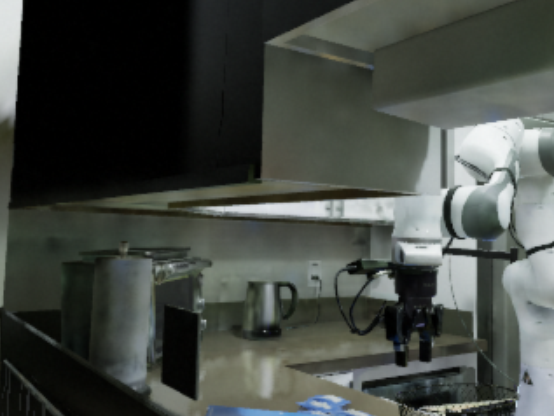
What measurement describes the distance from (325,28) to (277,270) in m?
1.881

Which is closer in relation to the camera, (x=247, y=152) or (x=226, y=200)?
(x=247, y=152)

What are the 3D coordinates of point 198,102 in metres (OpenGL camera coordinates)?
(-0.109, 0.147, -0.829)

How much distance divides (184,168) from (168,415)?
0.340m

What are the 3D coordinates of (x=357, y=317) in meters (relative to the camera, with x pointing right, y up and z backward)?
(0.364, -0.493, -2.723)

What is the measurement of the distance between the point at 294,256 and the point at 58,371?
1.355 meters

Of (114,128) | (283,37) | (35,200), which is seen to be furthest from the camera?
(35,200)

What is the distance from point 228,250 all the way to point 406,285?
4.582 ft

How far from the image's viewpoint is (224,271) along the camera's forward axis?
2.368 meters

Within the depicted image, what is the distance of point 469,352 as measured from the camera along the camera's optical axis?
2.186 metres

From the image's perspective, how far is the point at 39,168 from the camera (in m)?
1.627

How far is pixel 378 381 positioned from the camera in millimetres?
2031

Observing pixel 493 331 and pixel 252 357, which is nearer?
pixel 252 357

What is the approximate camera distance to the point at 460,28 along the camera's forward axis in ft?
2.101

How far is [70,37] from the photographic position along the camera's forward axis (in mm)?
1432

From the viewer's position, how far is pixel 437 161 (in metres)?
0.851

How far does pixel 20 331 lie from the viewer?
5.478ft
